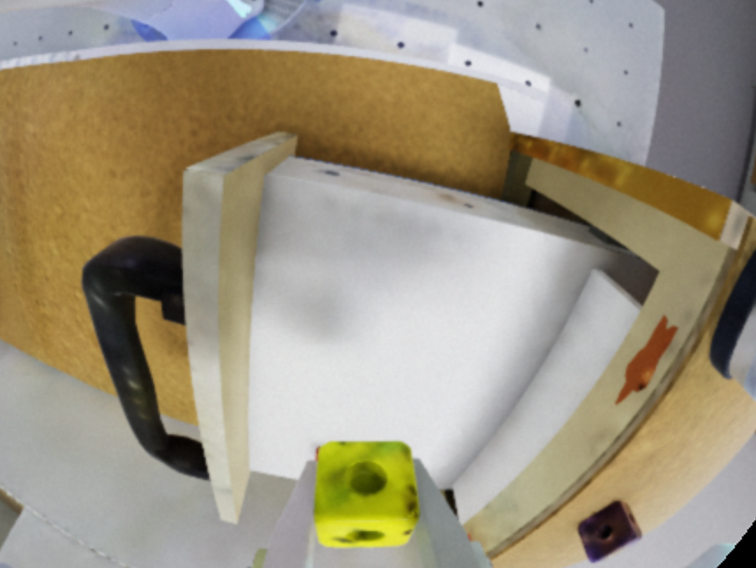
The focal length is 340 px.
Is the purple block at (600,526) left or right of the gripper, and by how much? Give it in inches. Positive means right. Answer: +6.3
What's the remaining forward stroke to the purple block at (600,526)? Give it in inches. Answer: 0.2
Check the wrist cam and decide if the hand goes up or down to aim at the purple block at (600,526). Answer: down
